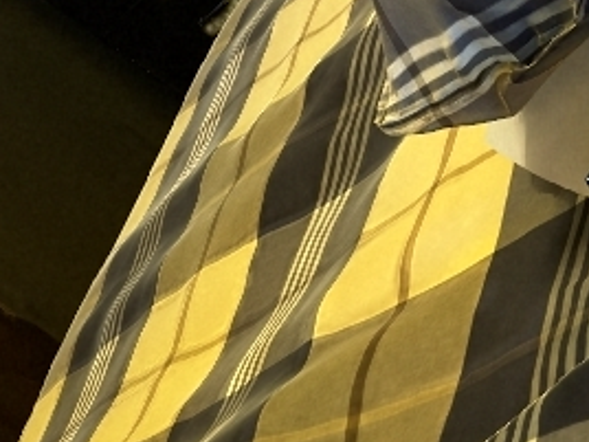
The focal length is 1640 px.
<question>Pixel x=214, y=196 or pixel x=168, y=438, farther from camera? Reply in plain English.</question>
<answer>That's pixel x=214, y=196.</answer>
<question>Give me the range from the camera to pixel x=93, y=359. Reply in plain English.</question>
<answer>Roughly 1306 mm.</answer>
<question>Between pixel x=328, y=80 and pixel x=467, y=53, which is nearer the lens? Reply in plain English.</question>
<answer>Pixel x=467, y=53 is closer to the camera.</answer>
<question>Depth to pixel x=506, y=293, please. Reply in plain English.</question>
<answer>About 756 mm from the camera.</answer>
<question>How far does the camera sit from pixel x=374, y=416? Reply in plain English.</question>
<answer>793 mm.</answer>
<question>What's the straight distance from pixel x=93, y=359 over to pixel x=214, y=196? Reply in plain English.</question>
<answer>Estimated: 173 mm.</answer>
